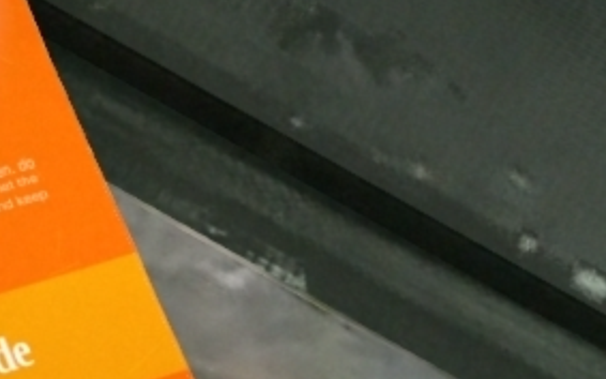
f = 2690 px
From this vantage point, how far off is the spot at pixel (52, 123)?
(1) 0.346 m
(2) 0.785 m
(3) 0.521 m
(4) 1.182 m
Answer:
1
Please tell me the depth of the spot at pixel (313, 358) as seen from the camera.
(1) 0.367 m
(2) 0.789 m
(3) 1.695 m
(4) 0.171 m
Answer:
1
Distance of the spot at pixel (429, 13) relative to the spot at pixel (52, 123)?
(1) 0.074 m
(2) 0.019 m
(3) 0.037 m
Answer:
1
How far is the spot at pixel (452, 243) from where the picture was taken?
(1) 0.384 m
(2) 0.239 m
Answer:
1
Is the spot at pixel (262, 43) nearer than 0.68 m to the camera or not?
(1) Yes
(2) No
Answer:
1
